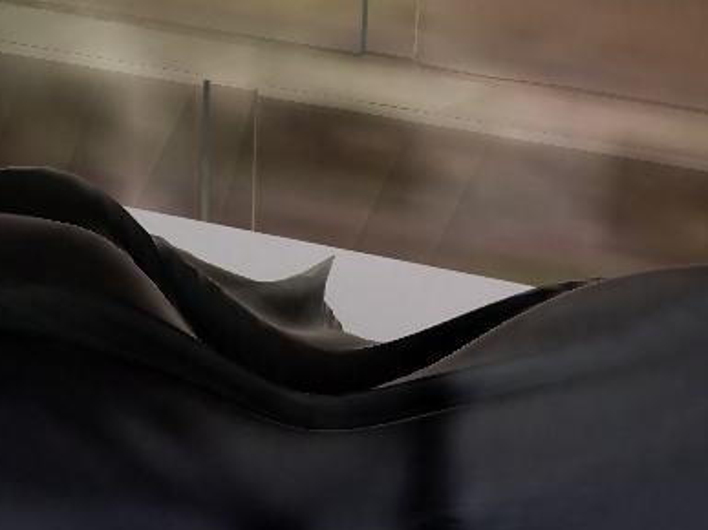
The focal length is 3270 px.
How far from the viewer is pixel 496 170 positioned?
0.650 m

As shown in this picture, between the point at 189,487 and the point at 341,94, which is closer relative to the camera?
the point at 189,487

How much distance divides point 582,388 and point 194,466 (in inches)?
2.33

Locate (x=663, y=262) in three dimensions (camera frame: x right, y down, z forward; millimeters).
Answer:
(62, -1, 652)

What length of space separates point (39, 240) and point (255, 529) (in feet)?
0.189

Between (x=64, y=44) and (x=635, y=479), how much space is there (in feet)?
0.718

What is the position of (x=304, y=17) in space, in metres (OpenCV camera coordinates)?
(-0.010, -0.049, 0.641)

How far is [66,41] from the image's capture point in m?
0.661

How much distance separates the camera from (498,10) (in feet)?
2.065

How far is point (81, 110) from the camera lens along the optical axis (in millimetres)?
667

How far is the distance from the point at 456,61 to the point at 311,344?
0.439 feet

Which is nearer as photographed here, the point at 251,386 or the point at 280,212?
the point at 251,386

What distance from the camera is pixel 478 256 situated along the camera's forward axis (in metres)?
0.662

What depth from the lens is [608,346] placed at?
49.3 centimetres

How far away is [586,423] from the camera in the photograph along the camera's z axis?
485 millimetres

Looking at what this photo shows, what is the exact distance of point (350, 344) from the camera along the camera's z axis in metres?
0.521

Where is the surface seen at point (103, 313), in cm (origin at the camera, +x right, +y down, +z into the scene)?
(-3.8, 0.7, 49.0)

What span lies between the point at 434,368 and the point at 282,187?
6.81 inches

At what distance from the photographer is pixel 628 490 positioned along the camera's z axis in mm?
481

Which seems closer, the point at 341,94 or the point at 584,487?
the point at 584,487

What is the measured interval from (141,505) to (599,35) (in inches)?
7.41
